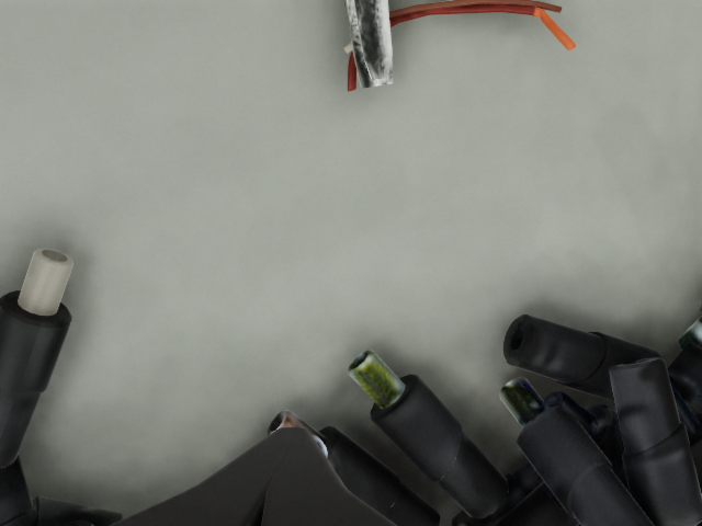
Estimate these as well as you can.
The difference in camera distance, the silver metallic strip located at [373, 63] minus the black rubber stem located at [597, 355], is -0.042 m.
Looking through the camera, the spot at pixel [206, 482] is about 0.080 m away.
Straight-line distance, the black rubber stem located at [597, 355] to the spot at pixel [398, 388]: 0.055 m.
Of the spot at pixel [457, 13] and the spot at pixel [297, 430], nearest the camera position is the spot at pixel [297, 430].
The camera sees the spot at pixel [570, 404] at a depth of 0.231 m.
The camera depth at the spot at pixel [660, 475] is 0.217 m.
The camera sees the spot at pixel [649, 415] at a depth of 0.220 m.
